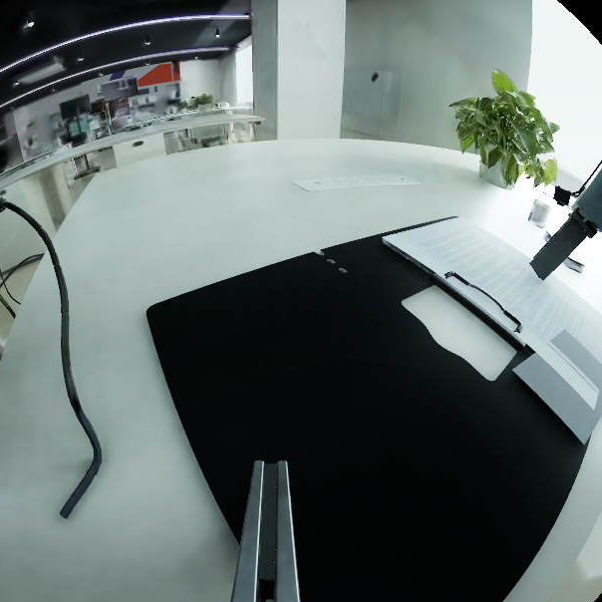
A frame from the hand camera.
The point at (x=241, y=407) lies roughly 0.06 metres from the fingertips.
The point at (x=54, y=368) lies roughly 0.21 metres from the fingertips.
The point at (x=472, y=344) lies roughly 0.20 metres from the fingertips.
